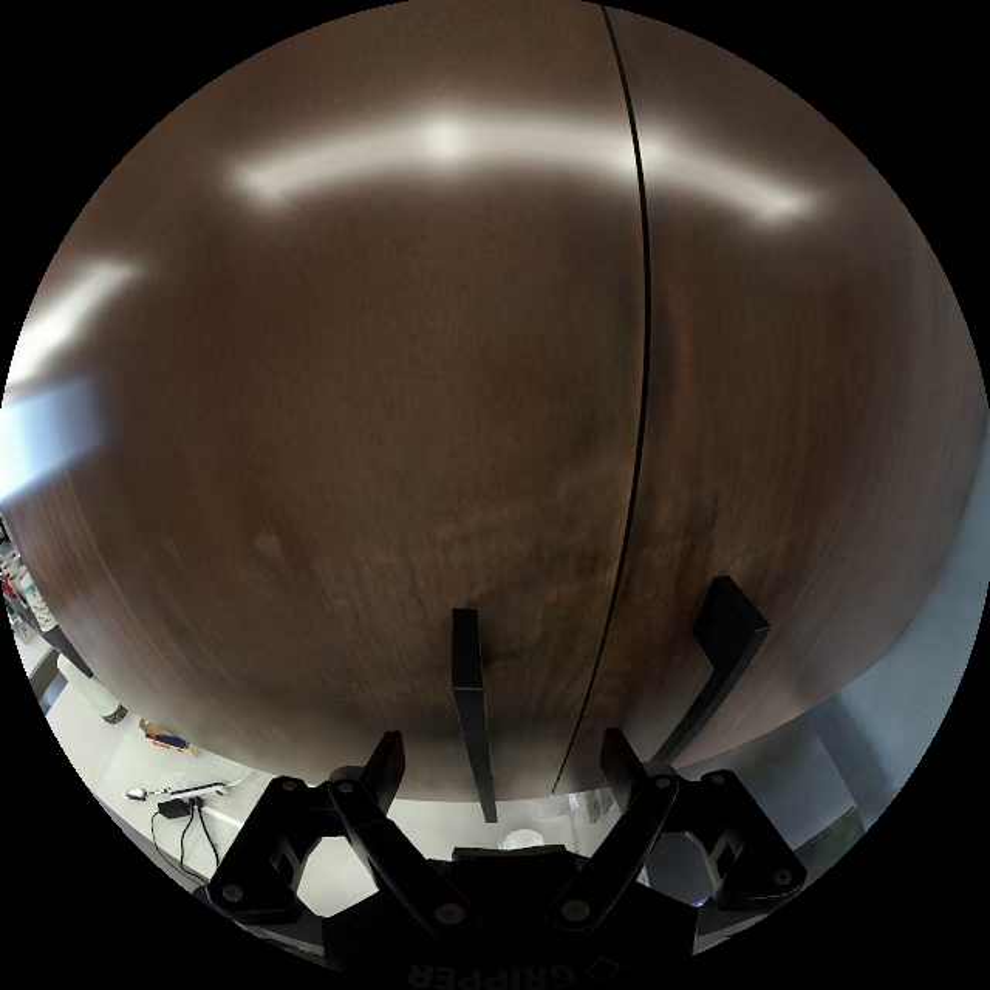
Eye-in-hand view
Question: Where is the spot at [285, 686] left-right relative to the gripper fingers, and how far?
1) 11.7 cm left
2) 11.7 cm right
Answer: 1) 11.7 cm left

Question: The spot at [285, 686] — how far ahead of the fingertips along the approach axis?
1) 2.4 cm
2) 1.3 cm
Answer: 2) 1.3 cm

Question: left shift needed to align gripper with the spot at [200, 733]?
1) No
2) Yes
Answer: 2) Yes

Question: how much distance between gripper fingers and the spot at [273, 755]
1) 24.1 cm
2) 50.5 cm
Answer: 1) 24.1 cm

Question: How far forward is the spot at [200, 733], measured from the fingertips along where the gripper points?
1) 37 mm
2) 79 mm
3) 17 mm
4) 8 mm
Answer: 2) 79 mm

